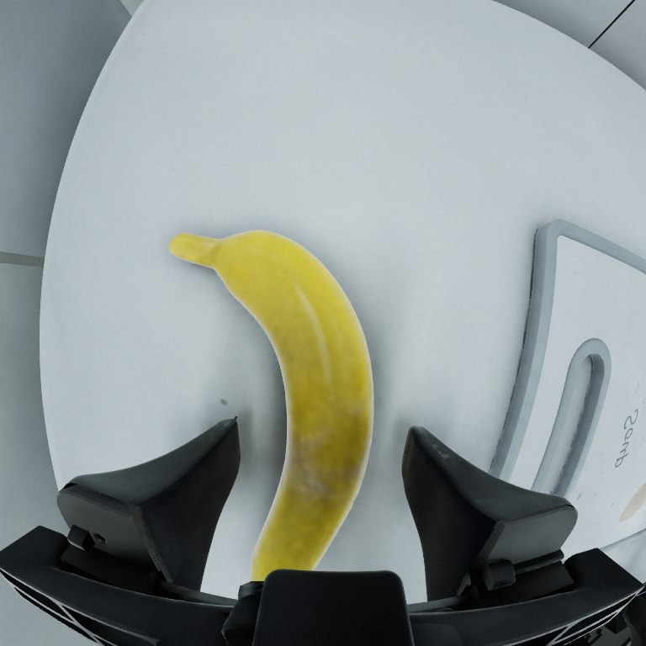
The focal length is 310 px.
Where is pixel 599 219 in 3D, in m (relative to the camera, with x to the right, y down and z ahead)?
(0.167, -0.063, 0.131)

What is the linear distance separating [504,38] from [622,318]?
0.196 m

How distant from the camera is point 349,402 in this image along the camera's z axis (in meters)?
0.103

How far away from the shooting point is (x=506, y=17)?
0.400ft

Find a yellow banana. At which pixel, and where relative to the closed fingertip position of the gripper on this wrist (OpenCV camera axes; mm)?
(289, 293), offset (-11, -56, -15)

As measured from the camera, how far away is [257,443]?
0.141 meters

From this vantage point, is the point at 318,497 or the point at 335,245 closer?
the point at 318,497

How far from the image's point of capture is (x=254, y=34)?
127 millimetres

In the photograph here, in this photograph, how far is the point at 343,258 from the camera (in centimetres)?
13.5

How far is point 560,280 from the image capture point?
0.123 meters

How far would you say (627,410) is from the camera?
0.417 feet

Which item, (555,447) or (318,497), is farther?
(555,447)

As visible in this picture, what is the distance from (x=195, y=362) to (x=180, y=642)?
0.411 feet

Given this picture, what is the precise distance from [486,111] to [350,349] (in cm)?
15.1

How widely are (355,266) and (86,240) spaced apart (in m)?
0.147

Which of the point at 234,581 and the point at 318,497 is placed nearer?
the point at 318,497

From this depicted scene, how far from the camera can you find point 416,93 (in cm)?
12.9

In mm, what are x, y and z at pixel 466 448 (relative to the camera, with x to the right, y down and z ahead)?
(73, 64, 140)
